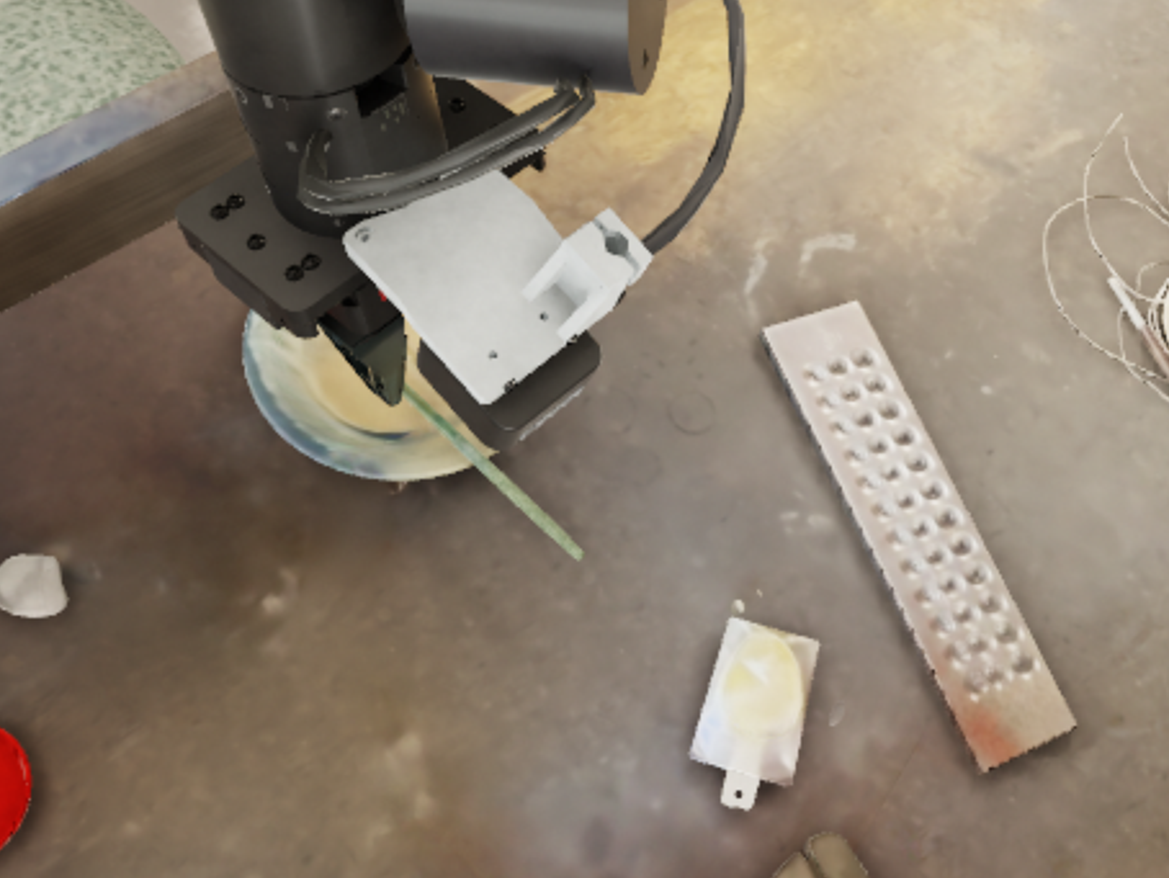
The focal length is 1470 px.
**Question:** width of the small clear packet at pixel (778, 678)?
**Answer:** 3.9 cm

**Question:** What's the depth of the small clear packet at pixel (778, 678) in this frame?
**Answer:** 55.3 cm

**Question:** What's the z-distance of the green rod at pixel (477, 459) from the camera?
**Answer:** 55.6 cm

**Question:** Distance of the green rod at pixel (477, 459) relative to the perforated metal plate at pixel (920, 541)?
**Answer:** 18.1 cm

